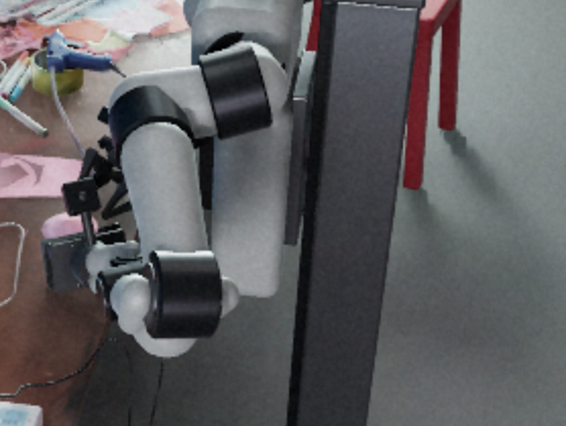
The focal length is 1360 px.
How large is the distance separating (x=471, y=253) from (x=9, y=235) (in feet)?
5.011

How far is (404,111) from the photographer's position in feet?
5.333

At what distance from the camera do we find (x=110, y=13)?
8.071 ft

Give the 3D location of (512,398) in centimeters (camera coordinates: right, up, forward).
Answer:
(46.8, -38.0, 280.1)

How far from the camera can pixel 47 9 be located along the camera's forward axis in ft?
8.028

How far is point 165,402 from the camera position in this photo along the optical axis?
2.726 meters

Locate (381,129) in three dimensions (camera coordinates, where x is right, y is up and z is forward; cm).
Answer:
(11.8, 10.0, 164.3)

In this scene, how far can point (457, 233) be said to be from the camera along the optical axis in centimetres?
326.5

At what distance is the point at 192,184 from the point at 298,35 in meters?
0.344

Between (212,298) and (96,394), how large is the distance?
148.0 centimetres

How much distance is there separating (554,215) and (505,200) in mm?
123

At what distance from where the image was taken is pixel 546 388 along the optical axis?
283.3 cm

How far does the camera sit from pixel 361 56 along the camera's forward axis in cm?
159.0

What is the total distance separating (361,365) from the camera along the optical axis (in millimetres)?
1859
